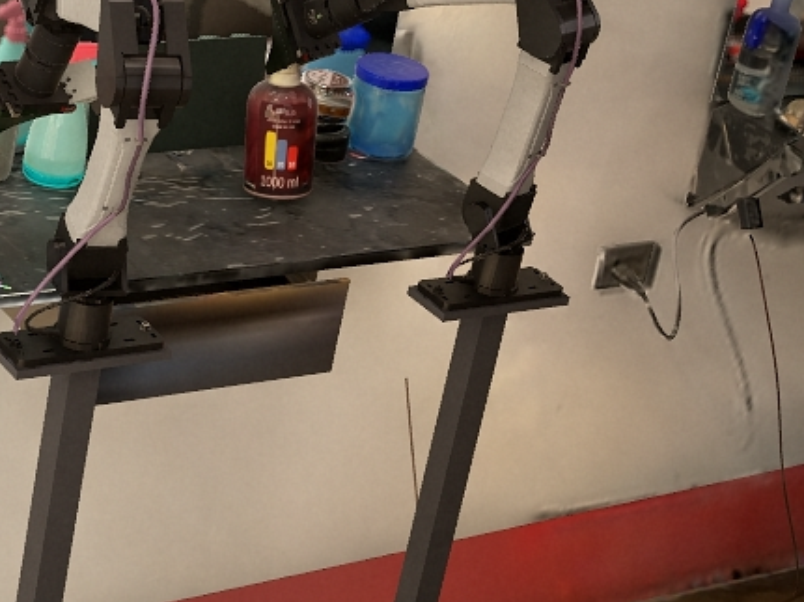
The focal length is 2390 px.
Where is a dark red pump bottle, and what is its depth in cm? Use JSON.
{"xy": [277, 109], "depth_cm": 329.5}
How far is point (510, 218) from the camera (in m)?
3.09
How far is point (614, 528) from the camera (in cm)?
439.5
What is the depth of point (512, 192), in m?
3.06
